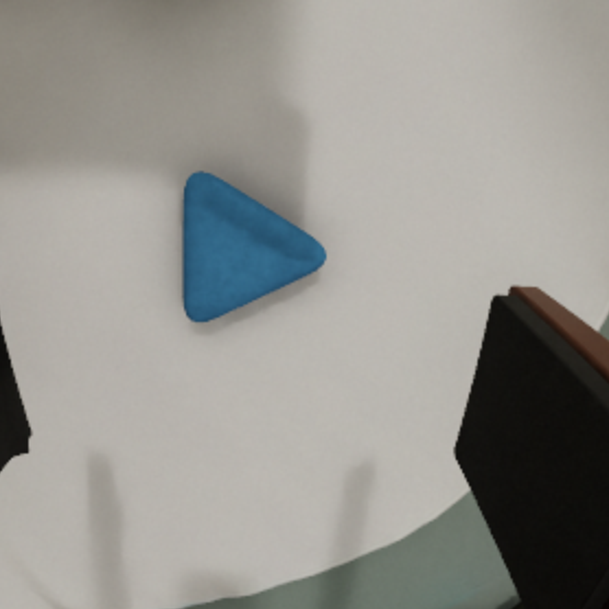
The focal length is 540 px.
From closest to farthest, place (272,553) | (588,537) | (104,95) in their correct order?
(588,537), (104,95), (272,553)

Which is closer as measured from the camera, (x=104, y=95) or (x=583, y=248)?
(x=104, y=95)

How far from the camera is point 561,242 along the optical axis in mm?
121

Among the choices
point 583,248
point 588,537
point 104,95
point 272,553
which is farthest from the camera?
point 272,553

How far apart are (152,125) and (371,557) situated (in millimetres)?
142

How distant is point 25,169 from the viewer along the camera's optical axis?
0.345 feet

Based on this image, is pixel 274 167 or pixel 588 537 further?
pixel 274 167

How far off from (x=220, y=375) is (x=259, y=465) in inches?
1.18

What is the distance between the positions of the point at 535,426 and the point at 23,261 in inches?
4.36

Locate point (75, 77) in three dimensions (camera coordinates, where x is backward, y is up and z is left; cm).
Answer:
(-9.9, 4.8, 4.7)

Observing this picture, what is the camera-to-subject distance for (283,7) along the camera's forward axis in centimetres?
9.7

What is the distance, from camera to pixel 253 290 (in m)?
0.11

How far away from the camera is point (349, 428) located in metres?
0.14

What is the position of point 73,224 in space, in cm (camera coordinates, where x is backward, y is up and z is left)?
(-11.1, 1.8, 5.1)

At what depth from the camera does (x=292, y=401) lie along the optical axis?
133mm

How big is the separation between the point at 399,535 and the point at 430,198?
103mm

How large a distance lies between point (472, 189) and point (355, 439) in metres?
0.07

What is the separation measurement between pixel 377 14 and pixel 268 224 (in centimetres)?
5.0

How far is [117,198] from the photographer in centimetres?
11.0

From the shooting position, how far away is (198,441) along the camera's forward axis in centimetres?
13.6

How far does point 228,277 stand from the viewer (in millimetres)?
112

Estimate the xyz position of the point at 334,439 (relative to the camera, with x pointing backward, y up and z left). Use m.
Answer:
(-0.138, -0.035, -0.008)
